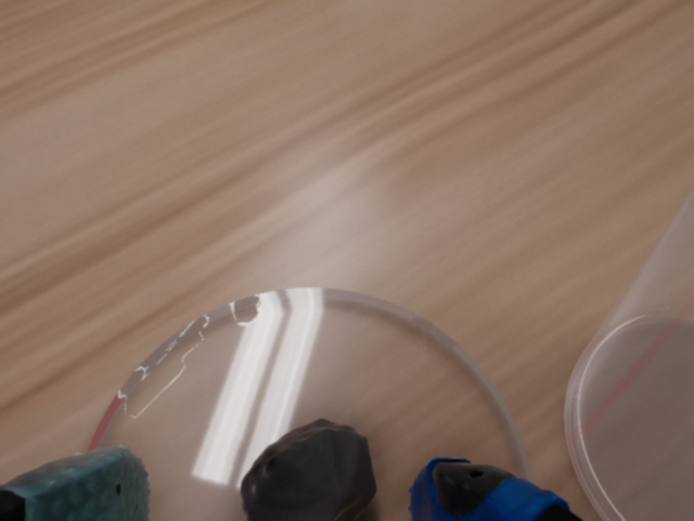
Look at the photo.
Is it the case that the spot at (622, 3) lies farther from the camera than the spot at (211, 226)? True or false? True
In this photo, does the spot at (217, 94) lie less than 0.28 metres from the point the shot was taken from? True or false? True
From this vantage point, how far off is the spot at (74, 288) (metres)? Round it. Around 0.16 metres
Estimate the distance from the camera to the spot at (42, 257). Use metres. Round it. Around 0.16 metres
I'd like the distance from the camera to the spot at (295, 134). Use metres. Round it. Around 0.18 metres
How much distance separates the camera from the spot at (536, 515) (metres)? Round it. Around 0.08 metres
Please estimate how far the spot at (217, 94) lies from the spot at (536, 515). Use metres. Round it. Around 0.15 metres
The spot at (622, 3) is how far from the spot at (74, 288) (metres)? Round it. Around 0.20 metres
